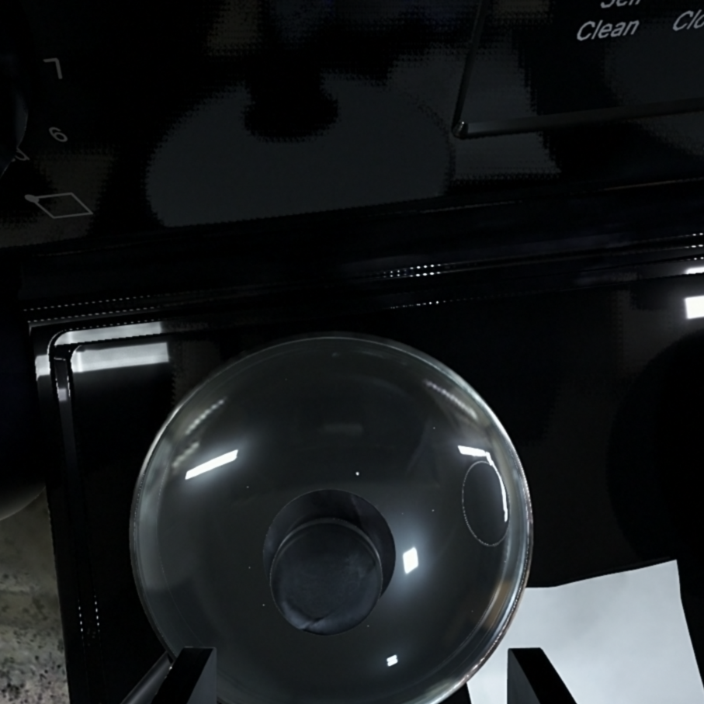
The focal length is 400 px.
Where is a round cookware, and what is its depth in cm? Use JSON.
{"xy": [295, 480], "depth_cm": 17.2}
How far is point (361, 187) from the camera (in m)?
0.131
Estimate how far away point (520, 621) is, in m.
0.291
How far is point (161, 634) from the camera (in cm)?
19.3
